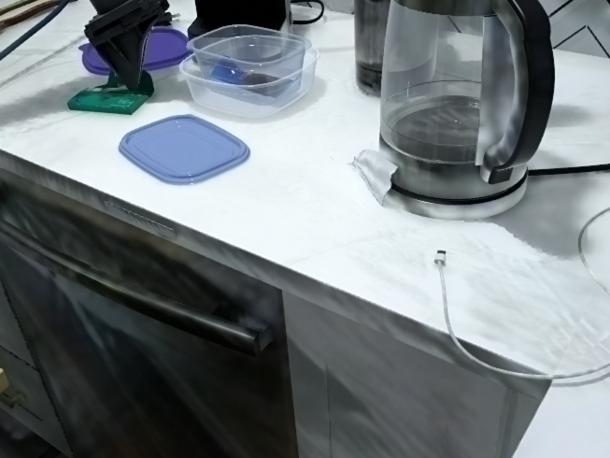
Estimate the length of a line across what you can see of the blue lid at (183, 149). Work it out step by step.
True span ≈ 11.8 cm
Edges: (135, 166), (231, 134)
Span in the image = √((231 - 135)² + (166 - 134)²) = 101 px
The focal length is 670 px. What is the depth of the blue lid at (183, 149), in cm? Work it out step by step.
Depth = focal length · true span / span in the image = 670 · 11.8 / 101 = 78.3 cm
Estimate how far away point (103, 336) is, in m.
0.971
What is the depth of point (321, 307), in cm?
59.9
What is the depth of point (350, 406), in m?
0.680
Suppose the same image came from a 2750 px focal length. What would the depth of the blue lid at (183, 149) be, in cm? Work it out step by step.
Depth = focal length · true span / span in the image = 2750 · 11.8 / 101 = 321.3 cm
